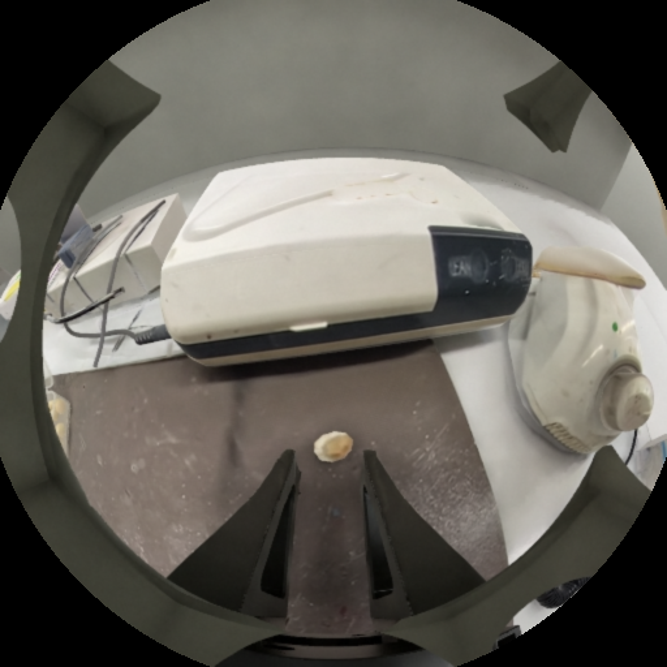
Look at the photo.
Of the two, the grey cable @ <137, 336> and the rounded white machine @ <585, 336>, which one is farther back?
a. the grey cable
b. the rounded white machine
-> a
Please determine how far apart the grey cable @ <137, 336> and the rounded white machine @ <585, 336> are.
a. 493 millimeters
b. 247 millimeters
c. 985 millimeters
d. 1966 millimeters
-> b
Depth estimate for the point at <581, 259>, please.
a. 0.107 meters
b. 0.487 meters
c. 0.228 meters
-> a
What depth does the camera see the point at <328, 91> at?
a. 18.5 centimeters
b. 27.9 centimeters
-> b
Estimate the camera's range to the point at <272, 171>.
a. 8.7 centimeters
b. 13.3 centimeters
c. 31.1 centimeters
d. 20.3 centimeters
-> b
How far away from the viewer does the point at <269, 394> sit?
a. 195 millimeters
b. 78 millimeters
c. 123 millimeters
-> c
